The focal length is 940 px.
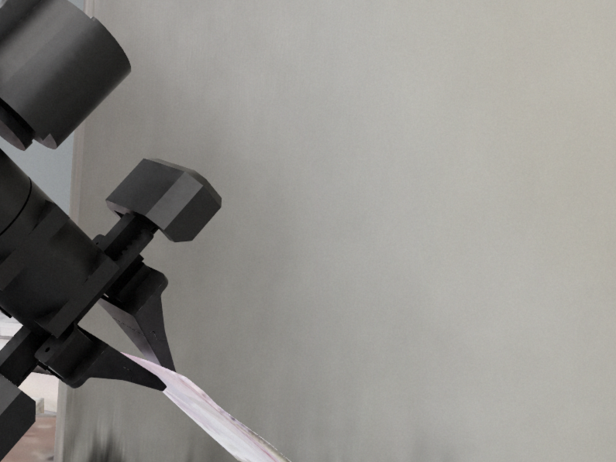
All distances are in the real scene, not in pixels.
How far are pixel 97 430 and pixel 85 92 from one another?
408 millimetres

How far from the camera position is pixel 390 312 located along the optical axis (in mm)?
746

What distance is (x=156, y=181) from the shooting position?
531 millimetres

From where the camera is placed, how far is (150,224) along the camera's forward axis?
0.522 m

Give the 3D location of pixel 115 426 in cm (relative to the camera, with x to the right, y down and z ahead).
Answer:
(-16.1, 16.4, 79.3)

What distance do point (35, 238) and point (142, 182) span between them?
3.39 inches

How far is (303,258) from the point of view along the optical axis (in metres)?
0.759

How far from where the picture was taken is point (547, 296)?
72.1 cm

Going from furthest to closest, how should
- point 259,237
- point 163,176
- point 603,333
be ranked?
point 259,237 → point 603,333 → point 163,176

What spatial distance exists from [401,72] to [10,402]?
40.5cm

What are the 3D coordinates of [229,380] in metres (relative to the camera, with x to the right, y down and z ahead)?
(-0.064, 0.122, 0.773)

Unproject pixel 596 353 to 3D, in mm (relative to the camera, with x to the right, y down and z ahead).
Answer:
(223, 95, 715)

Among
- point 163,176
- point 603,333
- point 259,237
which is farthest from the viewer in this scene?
point 259,237

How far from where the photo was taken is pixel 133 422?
79.0 cm

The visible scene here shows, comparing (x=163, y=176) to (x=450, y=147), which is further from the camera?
(x=450, y=147)

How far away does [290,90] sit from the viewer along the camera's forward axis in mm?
760

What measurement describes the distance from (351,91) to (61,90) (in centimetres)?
33.1

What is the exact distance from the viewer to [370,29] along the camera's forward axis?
0.747 m

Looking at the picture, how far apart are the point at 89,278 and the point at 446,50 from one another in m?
0.368

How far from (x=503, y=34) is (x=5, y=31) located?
0.400 metres

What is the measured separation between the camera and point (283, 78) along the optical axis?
29.98 inches
